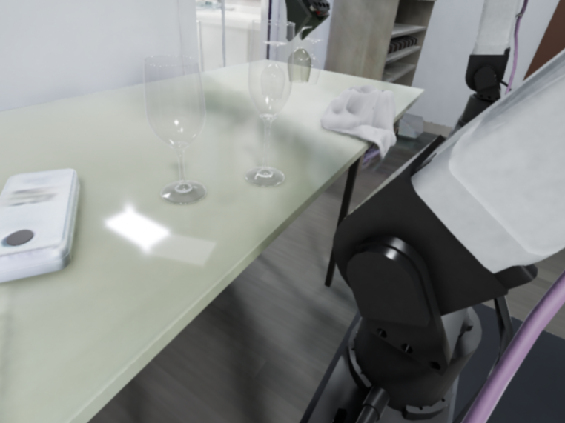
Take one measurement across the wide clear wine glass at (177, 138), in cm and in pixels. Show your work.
Real span ~ 16.5 cm
Opposite edges: (171, 55), (182, 204)
Apparent span = sqrt((182 - 171)**2 + (204 - 55)**2) = 149 px
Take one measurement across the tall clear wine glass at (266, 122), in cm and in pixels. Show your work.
Real span ~ 19.8 cm
Opposite edges: (263, 186), (273, 20)
Apparent span = sqrt((273 - 263)**2 + (186 - 20)**2) = 166 px
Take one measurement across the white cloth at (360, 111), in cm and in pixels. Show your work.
Real span ~ 12.8 cm
Opposite edges: (335, 97), (393, 130)
Apparent span = sqrt((393 - 335)**2 + (130 - 97)**2) = 67 px
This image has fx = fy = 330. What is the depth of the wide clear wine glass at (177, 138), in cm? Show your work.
Distance from the camera = focal length * real span / apparent span = 330 * 16.5 / 149 = 36.5 cm
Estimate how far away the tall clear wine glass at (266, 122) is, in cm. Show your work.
Distance from the camera = focal length * real span / apparent span = 330 * 19.8 / 166 = 39.4 cm
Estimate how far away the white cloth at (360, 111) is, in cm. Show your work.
Distance from the camera = focal length * real span / apparent span = 330 * 12.8 / 67 = 63.0 cm
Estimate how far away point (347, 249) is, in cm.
16.8
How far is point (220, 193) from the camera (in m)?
0.41
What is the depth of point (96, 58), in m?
0.72
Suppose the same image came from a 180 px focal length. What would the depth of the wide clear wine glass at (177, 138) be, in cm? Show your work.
Distance from the camera = focal length * real span / apparent span = 180 * 16.5 / 149 = 19.9 cm
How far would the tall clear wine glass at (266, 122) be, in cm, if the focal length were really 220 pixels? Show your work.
Distance from the camera = focal length * real span / apparent span = 220 * 19.8 / 166 = 26.2 cm
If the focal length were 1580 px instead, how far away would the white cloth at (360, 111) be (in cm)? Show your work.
Distance from the camera = focal length * real span / apparent span = 1580 * 12.8 / 67 = 301.9 cm
